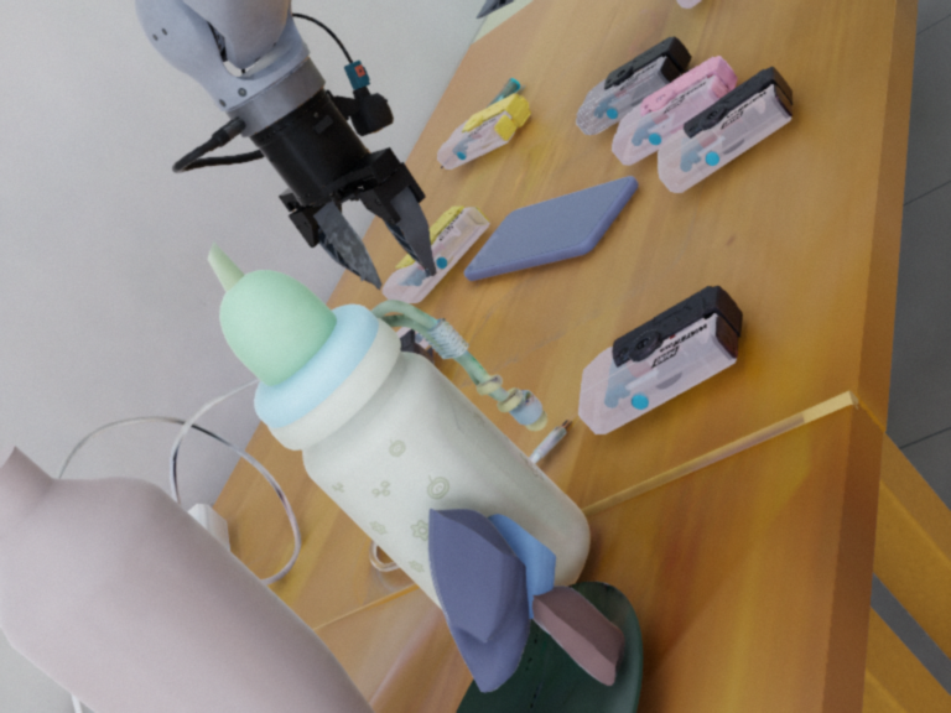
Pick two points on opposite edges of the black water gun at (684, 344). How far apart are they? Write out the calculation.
Actual size: about 10.0 cm
Edge pixels: (578, 407), (742, 311)
Size in pixels = sqrt((742 - 578)^2 + (407 - 311)^2) = 190 px
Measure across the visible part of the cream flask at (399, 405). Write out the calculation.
Actual size: about 9.8 cm
Edge pixels: (319, 486), (465, 340)
Size in pixels = sqrt((465 - 319)^2 + (486 - 340)^2) = 206 px
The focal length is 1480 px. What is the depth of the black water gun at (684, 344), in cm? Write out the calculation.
Depth = focal length * actual size / size in pixels = 1480 * 10.0 / 190 = 77.9 cm
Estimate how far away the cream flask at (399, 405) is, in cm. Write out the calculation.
Depth = focal length * actual size / size in pixels = 1480 * 9.8 / 206 = 70.4 cm
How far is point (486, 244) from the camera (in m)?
1.140
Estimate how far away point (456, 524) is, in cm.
62.9
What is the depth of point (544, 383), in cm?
90.1
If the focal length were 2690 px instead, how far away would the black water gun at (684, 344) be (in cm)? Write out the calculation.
Depth = focal length * actual size / size in pixels = 2690 * 10.0 / 190 = 141.6 cm
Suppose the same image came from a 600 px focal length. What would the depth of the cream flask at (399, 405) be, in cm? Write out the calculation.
Depth = focal length * actual size / size in pixels = 600 * 9.8 / 206 = 28.5 cm
